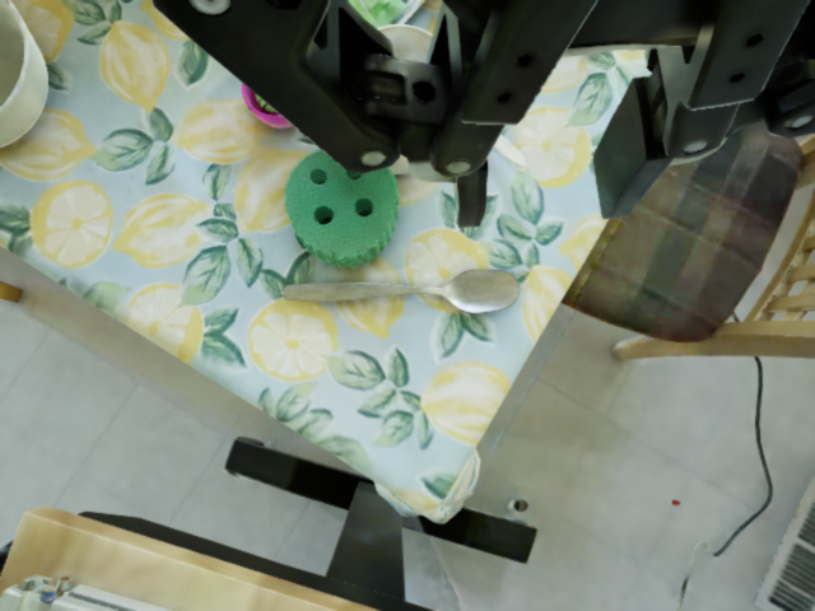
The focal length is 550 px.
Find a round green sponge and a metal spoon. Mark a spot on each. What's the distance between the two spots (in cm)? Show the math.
Round green sponge: at (310, 204), depth ≈ 46.2 cm
Metal spoon: at (465, 298), depth ≈ 49.0 cm
Difference in the image plane ≈ 15.4 cm
Depth difference = 49.0 - 46.2 = 2.8 cm
Straight-line distance = sqrt(difference in the image plane^2 + depth difference^2) = sqrt(15.4^2 + 2.8^2) = 15.7 cm
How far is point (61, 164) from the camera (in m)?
0.500
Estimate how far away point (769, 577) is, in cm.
117.9
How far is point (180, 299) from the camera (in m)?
0.487
